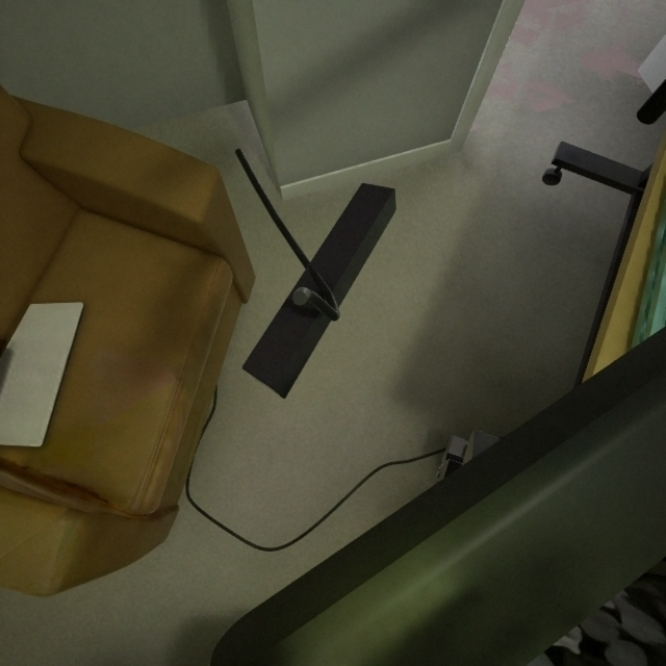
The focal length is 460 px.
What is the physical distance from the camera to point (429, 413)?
1.412m

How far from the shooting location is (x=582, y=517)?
0.368ft

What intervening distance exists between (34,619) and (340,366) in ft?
3.500

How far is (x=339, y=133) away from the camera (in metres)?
1.405

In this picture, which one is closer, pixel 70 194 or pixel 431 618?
pixel 431 618

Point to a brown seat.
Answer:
(114,274)

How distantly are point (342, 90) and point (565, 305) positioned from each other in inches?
38.12

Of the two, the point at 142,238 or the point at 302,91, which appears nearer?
the point at 142,238

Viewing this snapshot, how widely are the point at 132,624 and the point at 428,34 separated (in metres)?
1.710

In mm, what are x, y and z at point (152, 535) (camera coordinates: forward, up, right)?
(1068, -465, -415)

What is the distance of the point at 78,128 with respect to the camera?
0.912m

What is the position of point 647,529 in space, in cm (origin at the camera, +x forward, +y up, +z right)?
(11.5, -4.8, 7.8)

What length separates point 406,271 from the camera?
155.0cm

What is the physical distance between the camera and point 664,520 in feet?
0.379

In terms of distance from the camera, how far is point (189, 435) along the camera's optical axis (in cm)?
119.7

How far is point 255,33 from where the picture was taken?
3.409 ft

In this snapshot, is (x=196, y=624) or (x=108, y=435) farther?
(x=196, y=624)

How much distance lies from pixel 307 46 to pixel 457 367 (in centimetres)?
97.3
